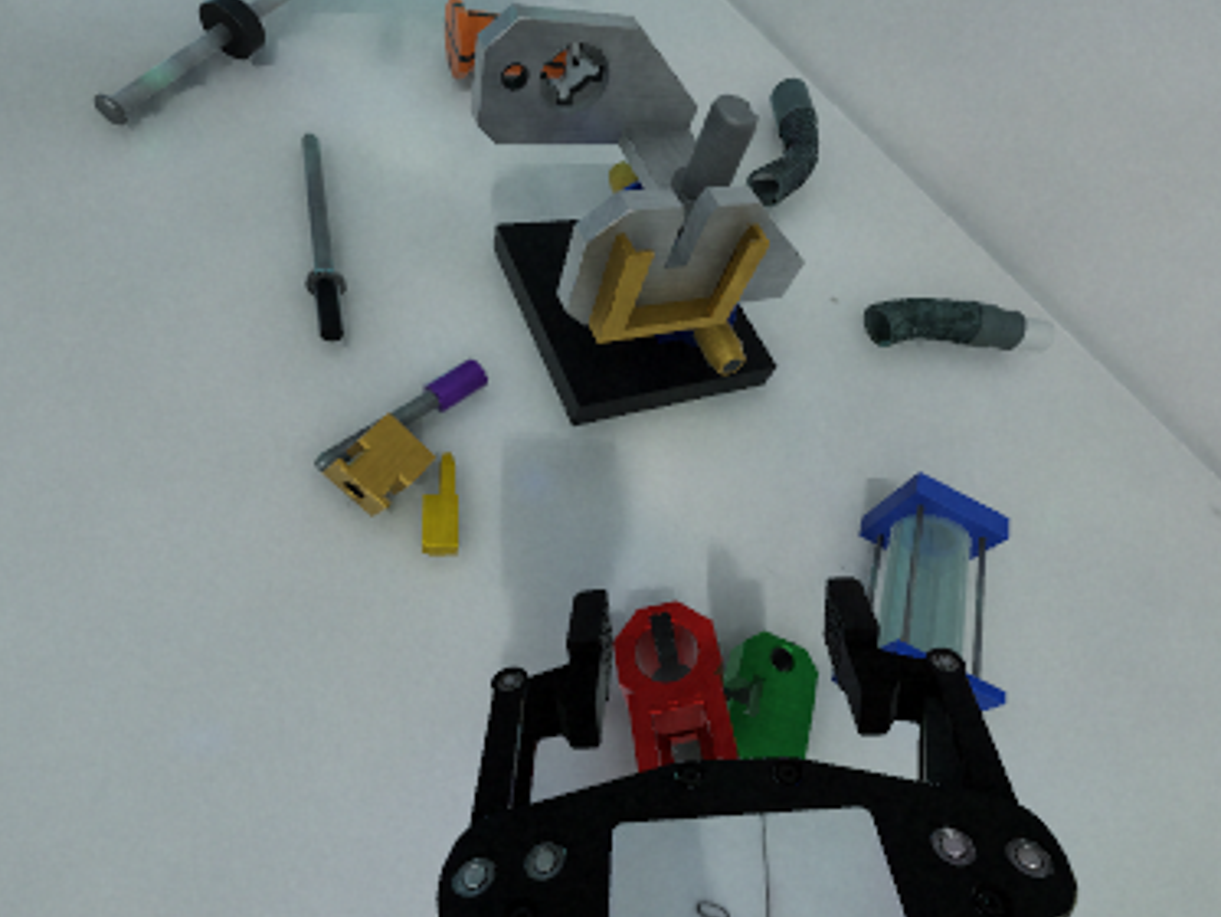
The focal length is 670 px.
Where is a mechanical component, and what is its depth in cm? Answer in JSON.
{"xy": [607, 306], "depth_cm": 22.4}
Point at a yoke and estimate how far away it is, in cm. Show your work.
Location: (649, 627)
Opposite edges: (659, 606), (682, 742)
Size in the image = √((682 − 659)² + (742 − 606)²) = 138 px
Real size ≈ 4.8 cm
Depth = focal length × real size ÷ size in the image = 670 × 4.8 ÷ 138 = 23.3 cm
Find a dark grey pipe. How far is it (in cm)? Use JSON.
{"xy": [931, 316], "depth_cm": 39.3}
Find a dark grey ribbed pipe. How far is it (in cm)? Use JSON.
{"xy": [787, 99], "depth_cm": 47.6}
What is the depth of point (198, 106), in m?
0.332
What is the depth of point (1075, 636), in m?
0.330
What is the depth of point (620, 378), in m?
0.302
